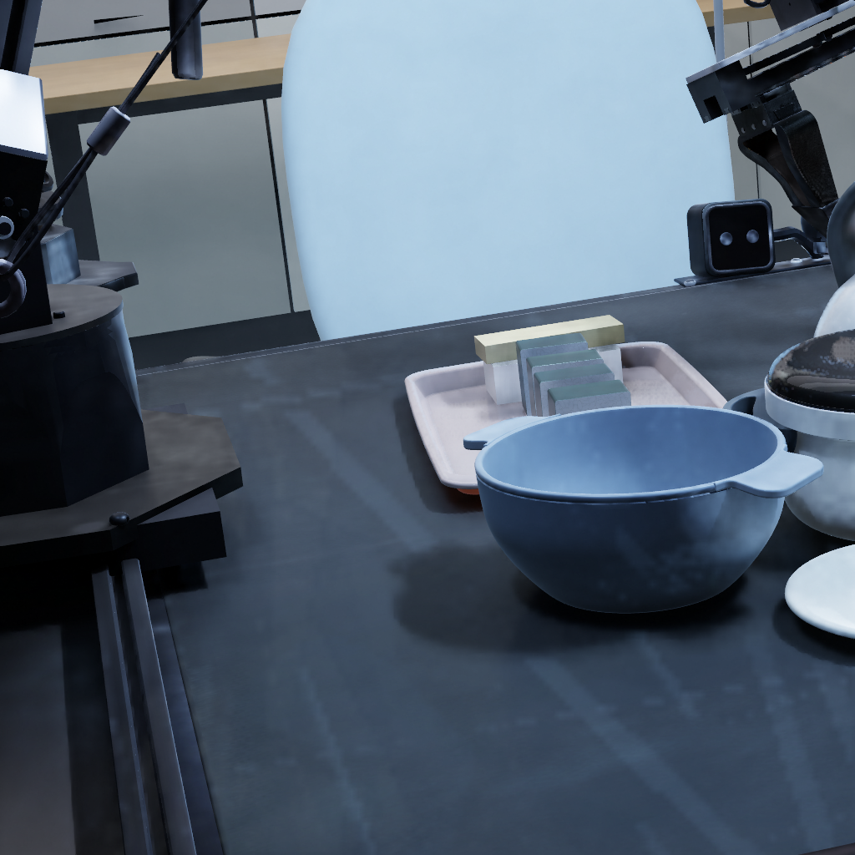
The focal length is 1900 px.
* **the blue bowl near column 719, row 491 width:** 4.6 inches
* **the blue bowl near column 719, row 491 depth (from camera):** 27.0 inches
